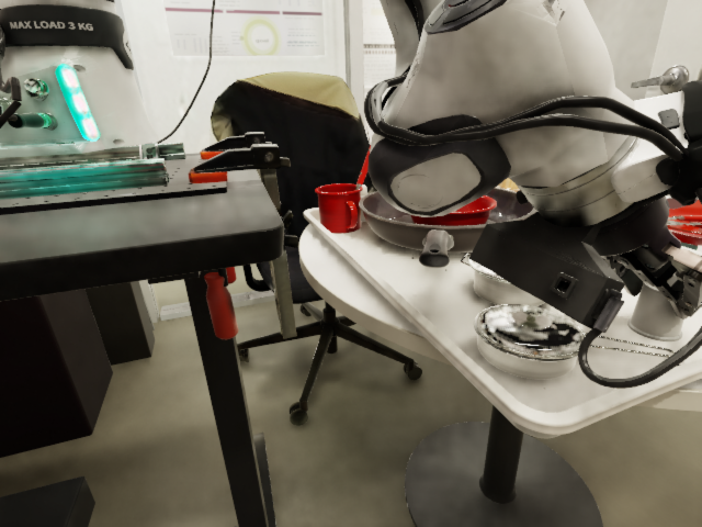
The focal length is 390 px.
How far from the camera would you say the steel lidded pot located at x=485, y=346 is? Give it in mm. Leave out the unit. 365
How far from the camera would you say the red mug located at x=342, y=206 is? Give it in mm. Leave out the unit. 722
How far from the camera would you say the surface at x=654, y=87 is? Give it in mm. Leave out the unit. 1394
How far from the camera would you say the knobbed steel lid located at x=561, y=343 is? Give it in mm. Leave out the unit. 331
